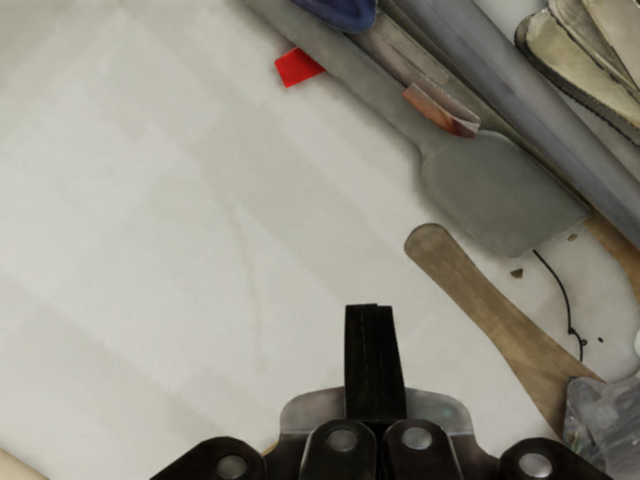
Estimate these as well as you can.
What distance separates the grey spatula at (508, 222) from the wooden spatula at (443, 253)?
About 4.3 cm apart.

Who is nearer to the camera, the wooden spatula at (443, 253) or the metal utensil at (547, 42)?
The metal utensil is closer to the camera.

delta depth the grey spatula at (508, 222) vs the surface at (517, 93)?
About 7.7 cm further away.

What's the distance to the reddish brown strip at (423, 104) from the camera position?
It's 40.0 cm away.

